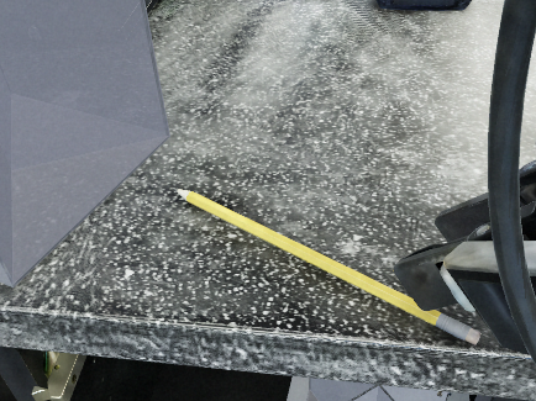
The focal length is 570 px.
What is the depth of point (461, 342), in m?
0.26
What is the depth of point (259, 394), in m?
0.67
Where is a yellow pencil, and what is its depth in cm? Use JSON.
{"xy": [356, 276], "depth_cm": 28.5}
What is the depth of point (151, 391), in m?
0.68
